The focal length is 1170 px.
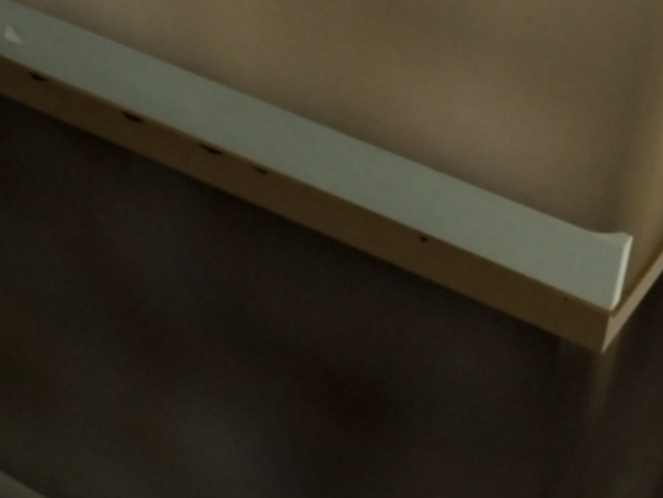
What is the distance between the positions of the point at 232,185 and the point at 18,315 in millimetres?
415

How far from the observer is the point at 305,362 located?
973 millimetres

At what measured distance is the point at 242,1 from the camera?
0.791 metres

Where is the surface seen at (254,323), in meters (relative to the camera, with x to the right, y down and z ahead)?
(-0.064, 0.062, 0.985)

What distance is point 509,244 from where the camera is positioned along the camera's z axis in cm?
76.3

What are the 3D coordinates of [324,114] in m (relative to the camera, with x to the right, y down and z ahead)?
(-0.004, -0.090, 0.802)

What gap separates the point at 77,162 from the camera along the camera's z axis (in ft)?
3.300

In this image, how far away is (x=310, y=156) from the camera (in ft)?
2.725

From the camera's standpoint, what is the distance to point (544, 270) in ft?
2.481

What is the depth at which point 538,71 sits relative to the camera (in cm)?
67.7

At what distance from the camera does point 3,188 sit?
109.9cm

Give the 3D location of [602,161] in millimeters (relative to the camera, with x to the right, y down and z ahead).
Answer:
(161, -52, 685)

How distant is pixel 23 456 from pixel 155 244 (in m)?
0.524

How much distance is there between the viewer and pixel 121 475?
129.1cm

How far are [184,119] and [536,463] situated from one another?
1.210 feet
